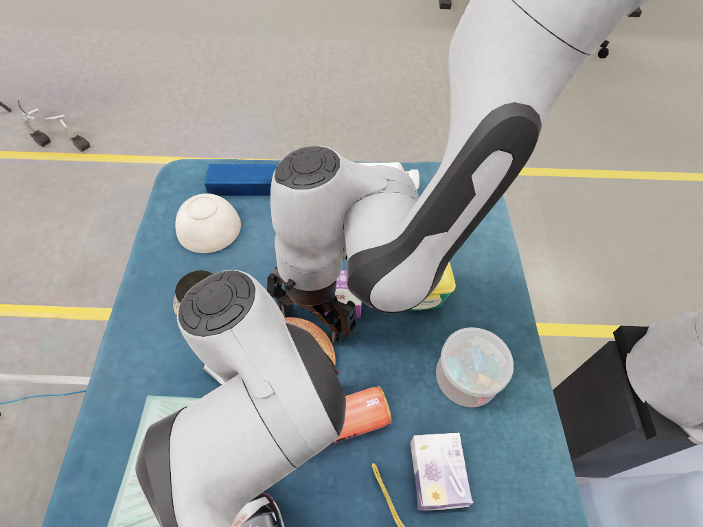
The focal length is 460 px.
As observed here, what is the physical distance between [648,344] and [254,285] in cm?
60.7

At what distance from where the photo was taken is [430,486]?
1.923ft

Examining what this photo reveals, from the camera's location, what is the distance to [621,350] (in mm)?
732

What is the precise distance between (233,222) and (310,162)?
1.268ft

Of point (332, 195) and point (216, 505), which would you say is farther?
point (332, 195)

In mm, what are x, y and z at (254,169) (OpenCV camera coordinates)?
(-191, -184, 901)

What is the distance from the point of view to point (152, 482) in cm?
34.3

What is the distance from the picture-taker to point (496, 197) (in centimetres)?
41.7

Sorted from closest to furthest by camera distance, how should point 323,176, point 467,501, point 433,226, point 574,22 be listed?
point 574,22 → point 433,226 → point 323,176 → point 467,501

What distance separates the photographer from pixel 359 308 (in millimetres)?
732

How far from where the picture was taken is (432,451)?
0.61 m

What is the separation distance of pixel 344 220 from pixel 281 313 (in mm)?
148

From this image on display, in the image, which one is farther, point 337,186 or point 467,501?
point 467,501

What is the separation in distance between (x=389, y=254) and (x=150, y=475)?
0.27 m

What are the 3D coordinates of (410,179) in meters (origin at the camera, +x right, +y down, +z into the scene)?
(0.071, -0.101, 0.552)

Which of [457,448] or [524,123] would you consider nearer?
[524,123]

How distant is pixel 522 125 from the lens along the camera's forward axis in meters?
0.37

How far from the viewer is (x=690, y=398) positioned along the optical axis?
615 millimetres

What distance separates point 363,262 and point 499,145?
17.0cm

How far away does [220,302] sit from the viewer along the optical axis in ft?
1.26

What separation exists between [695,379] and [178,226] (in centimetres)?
81.4

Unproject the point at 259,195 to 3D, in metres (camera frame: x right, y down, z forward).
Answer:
(-0.183, -0.135, 0.908)

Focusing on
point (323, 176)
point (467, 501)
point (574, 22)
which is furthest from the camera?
point (467, 501)
